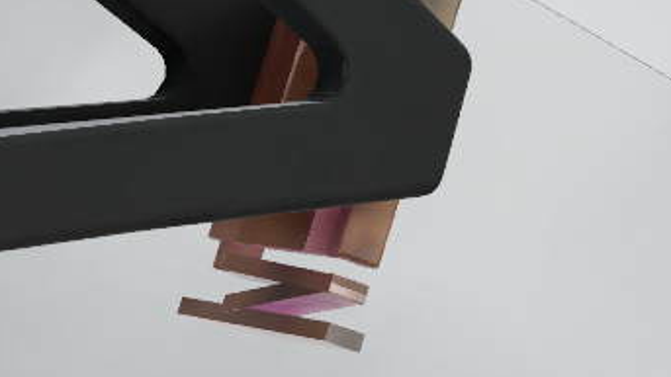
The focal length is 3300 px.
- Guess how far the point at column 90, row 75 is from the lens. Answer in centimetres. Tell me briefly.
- About 41.0 cm.
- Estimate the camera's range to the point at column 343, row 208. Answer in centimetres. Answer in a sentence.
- It's 31.4 cm away.
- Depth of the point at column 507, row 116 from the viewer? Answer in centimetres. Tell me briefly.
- About 41.1 cm.
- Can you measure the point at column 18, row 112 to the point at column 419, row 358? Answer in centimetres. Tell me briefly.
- Best guess: 7.8 cm.
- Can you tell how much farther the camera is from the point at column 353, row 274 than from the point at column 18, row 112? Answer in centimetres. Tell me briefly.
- Looks like 6.6 cm.
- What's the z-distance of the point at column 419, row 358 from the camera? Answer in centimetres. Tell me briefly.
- About 38.8 cm from the camera.
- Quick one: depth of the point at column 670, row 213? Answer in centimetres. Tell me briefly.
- 40.3 cm.
